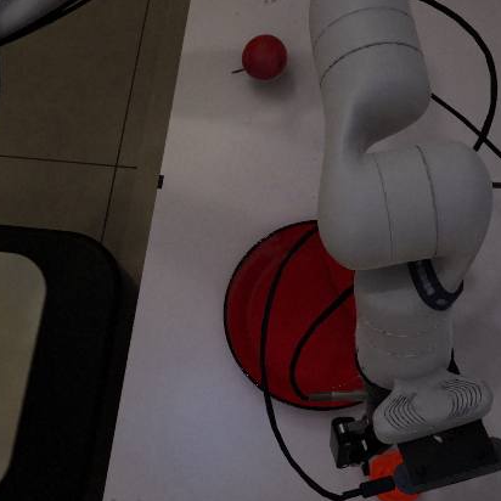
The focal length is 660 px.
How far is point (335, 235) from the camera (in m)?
0.39
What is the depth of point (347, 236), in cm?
38.1
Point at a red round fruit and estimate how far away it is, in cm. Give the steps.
Pixel: (265, 56)
Edge pixels: (253, 78), (275, 37)
Span in the image = √((275 - 253)² + (78 - 37)²) = 47 px
Physical span ≈ 6.2 cm
Distance = focal length · physical span / span in the image = 660 · 6.2 / 47 = 87.1 cm
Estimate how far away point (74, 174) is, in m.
1.53
